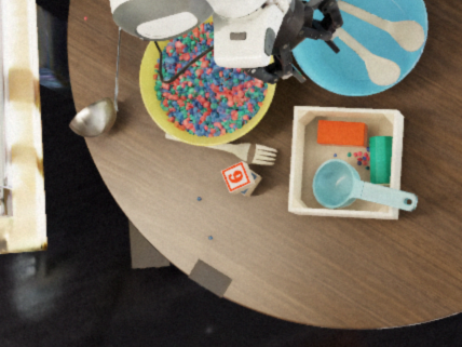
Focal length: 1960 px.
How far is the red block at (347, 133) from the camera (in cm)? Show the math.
Real size: about 6.2 cm
Edge pixels: (317, 132), (366, 135)
Size in the image = sqrt((366 - 317)^2 + (135 - 132)^2) = 49 px
Depth = focal length * real size / size in the image = 1960 * 6.2 / 49 = 248.0 cm
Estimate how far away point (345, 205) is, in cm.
245.2
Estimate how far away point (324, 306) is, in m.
2.478
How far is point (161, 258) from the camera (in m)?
3.474
